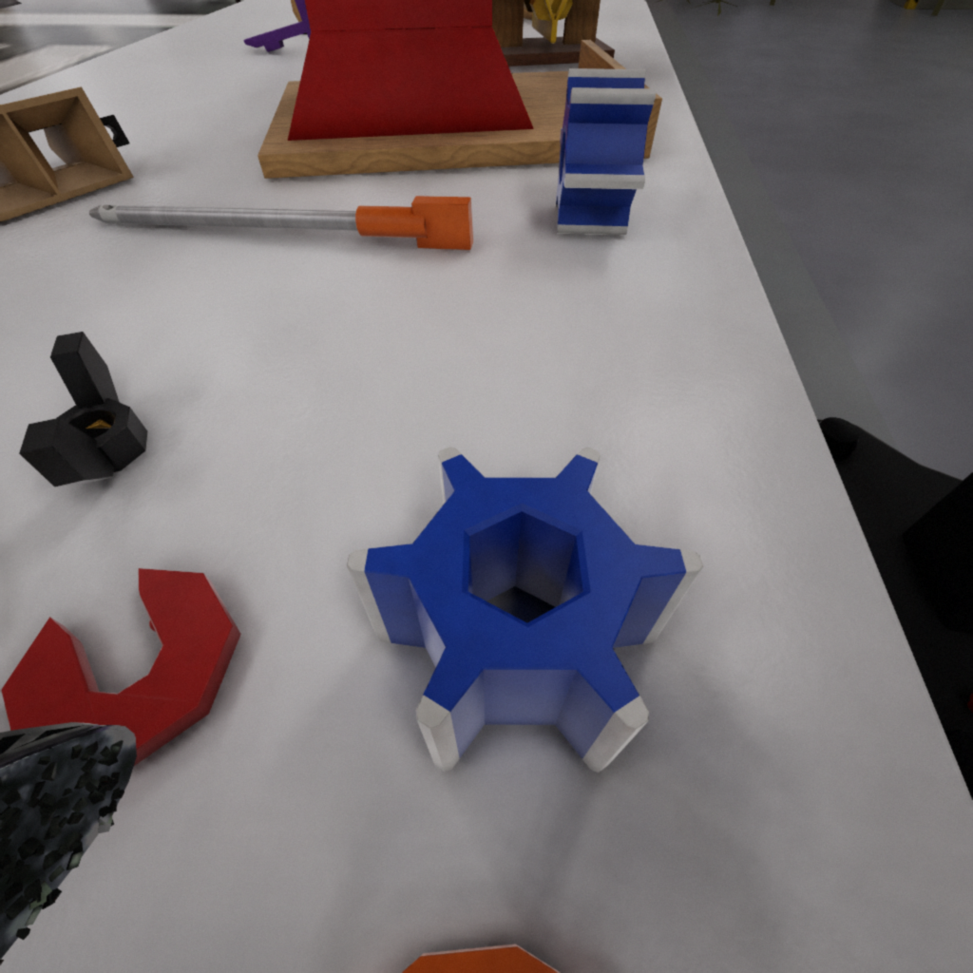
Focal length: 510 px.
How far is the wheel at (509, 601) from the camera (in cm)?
9.4
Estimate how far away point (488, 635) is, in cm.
9.2
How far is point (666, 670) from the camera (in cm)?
12.5
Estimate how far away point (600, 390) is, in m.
0.192
